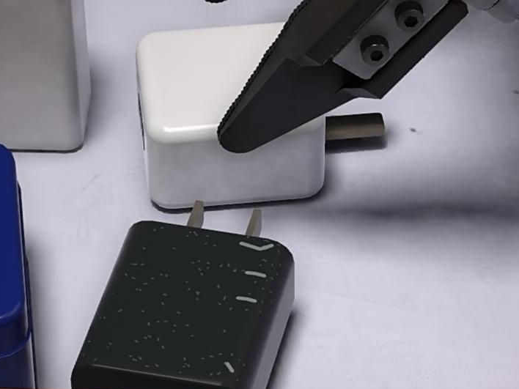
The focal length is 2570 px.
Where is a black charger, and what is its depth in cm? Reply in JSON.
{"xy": [169, 316], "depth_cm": 49.3}
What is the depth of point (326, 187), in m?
0.549
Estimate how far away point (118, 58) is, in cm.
58.1
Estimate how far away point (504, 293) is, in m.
0.526
